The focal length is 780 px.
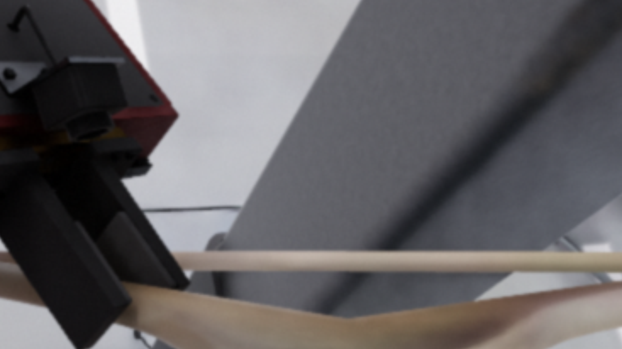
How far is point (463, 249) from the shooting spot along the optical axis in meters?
0.506

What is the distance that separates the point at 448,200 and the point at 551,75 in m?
0.103

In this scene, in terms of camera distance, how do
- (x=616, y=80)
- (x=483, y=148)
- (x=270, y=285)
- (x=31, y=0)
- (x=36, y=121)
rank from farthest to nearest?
(x=270, y=285)
(x=483, y=148)
(x=616, y=80)
(x=31, y=0)
(x=36, y=121)

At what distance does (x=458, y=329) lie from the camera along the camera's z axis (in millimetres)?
232

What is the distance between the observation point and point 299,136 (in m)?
0.570

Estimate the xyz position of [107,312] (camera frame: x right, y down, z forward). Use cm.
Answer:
(-6.8, 4.6, 25.3)

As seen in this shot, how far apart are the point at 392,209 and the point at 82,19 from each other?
205 millimetres

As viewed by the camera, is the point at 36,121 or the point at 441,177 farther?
the point at 441,177

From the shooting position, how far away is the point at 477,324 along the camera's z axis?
9.34 inches

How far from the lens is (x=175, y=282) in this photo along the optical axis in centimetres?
27.9

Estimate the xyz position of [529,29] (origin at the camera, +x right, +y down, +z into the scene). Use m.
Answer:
(0.091, -0.061, 0.351)

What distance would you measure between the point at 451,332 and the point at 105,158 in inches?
5.92

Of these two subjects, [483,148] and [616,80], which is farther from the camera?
[483,148]

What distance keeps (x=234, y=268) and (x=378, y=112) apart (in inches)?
6.30

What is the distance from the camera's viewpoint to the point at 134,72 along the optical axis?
34.8 cm

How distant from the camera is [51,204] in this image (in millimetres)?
264

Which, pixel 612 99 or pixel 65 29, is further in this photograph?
pixel 612 99

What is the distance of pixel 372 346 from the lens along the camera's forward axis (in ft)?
0.709

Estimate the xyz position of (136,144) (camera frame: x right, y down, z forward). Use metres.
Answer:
(-0.071, -0.012, 0.314)

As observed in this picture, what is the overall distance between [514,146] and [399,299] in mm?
203

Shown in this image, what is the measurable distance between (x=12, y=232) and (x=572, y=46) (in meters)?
0.234

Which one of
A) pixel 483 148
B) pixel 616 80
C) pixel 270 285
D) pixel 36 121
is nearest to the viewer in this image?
pixel 36 121

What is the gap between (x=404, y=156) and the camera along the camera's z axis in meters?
0.443
